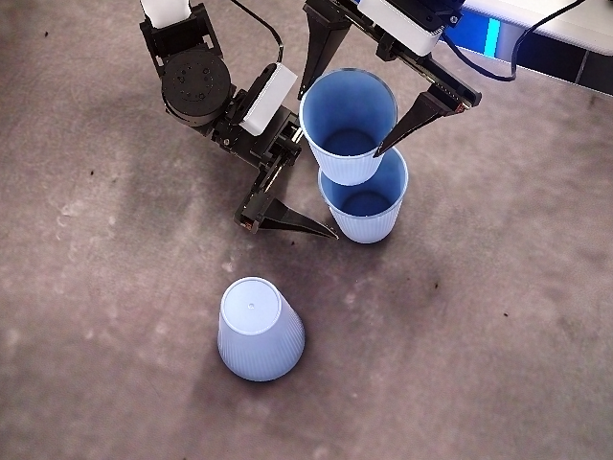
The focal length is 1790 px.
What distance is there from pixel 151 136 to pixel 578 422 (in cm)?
50.5

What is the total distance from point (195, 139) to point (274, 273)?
0.163m

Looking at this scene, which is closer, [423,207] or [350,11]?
[350,11]

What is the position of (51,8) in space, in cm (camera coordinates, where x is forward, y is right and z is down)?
(183.7, -26.3, -22.8)

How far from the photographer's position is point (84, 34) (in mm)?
1825

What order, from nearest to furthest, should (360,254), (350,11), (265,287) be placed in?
(350,11)
(265,287)
(360,254)

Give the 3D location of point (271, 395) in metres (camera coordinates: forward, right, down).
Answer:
(1.683, -0.033, 0.156)

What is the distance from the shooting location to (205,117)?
1639mm

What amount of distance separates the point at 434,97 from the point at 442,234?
0.961 ft

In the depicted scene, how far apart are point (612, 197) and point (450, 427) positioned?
0.278 metres

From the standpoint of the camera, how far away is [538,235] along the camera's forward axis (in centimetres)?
172.1

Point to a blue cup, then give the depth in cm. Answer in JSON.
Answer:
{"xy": [355, 127], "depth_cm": 160.7}

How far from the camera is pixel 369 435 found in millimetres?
1664

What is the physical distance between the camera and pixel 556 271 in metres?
1.707

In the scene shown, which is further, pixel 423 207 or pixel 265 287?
pixel 423 207

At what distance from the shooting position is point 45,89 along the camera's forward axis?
180.6 centimetres

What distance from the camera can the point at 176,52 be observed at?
5.589ft

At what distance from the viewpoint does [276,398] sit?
1.682 m
